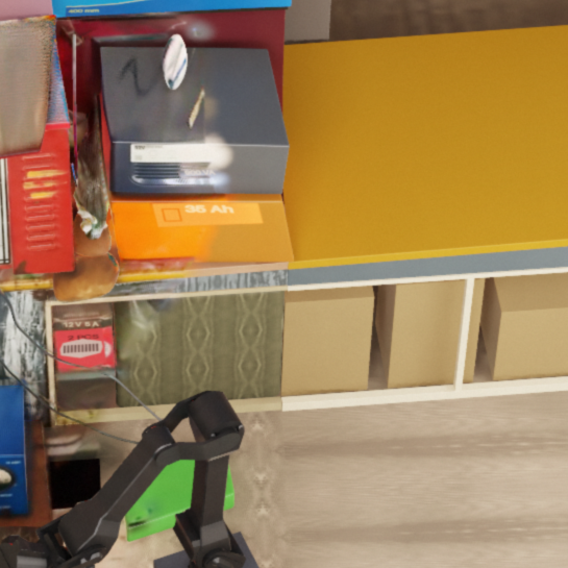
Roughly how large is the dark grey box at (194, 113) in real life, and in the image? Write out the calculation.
Actual size ≈ 28.1 cm
Edges: (101, 112), (282, 115)
Apparent size = √((282 - 101)² + (115 - 112)²) = 181 px
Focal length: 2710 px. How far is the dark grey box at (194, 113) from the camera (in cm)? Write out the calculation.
Distance from the camera = focal length × actual size / apparent size = 2710 × 28.1 / 181 = 420.7 cm
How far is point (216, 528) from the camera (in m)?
3.885
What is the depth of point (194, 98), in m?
4.237
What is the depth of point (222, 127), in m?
4.199
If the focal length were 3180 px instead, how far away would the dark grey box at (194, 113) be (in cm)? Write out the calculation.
Distance from the camera = focal length × actual size / apparent size = 3180 × 28.1 / 181 = 493.7 cm
